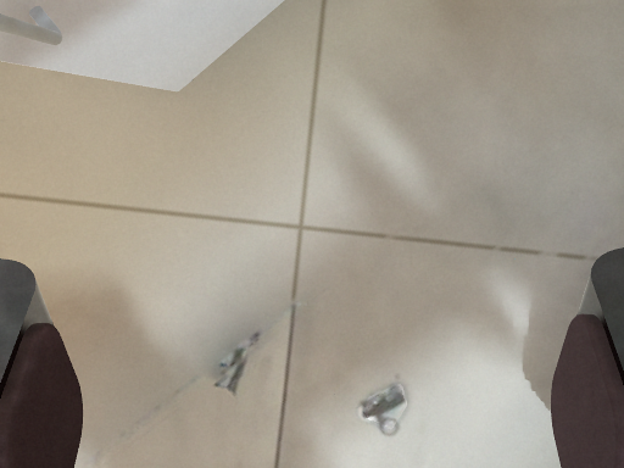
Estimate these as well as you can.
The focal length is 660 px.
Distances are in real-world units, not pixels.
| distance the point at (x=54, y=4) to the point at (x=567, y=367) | 37.0 centimeters |
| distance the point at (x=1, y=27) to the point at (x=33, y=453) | 26.1 centimeters |
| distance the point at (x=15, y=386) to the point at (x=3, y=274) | 2.7 centimeters |
